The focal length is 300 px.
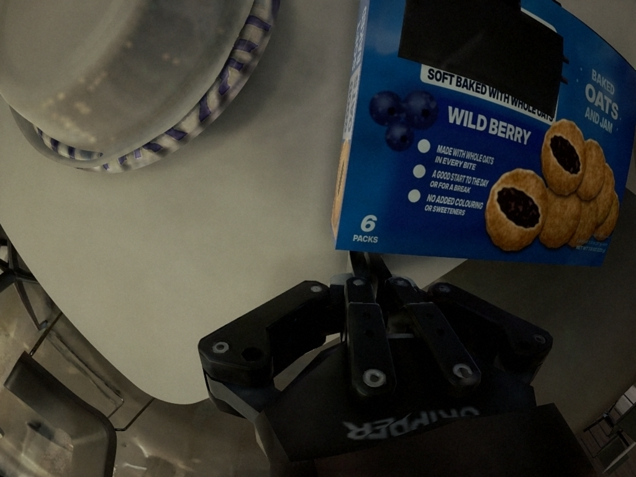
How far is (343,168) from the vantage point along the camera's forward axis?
0.131 meters

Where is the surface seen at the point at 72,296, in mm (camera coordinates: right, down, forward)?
(-190, 45, 174)

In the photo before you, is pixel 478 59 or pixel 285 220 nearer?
pixel 478 59

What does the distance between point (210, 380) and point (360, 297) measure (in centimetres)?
6.2

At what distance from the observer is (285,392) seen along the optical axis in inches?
2.83

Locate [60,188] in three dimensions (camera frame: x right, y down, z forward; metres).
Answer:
(-0.171, -0.033, 0.145)

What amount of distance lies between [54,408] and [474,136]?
1.469 meters

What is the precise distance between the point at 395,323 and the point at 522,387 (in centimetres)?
5.4

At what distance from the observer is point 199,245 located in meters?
0.166

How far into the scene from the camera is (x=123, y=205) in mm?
153

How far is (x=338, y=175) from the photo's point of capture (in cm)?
14.9

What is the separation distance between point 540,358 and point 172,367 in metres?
0.235

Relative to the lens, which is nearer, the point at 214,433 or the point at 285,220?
the point at 285,220

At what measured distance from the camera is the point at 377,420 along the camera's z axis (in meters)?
0.063

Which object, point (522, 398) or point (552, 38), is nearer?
point (522, 398)

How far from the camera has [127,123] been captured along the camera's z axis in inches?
3.96

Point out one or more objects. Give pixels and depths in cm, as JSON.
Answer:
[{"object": "blue snack box", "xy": [546, 177], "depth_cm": 12.0}]

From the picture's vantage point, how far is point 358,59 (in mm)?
110
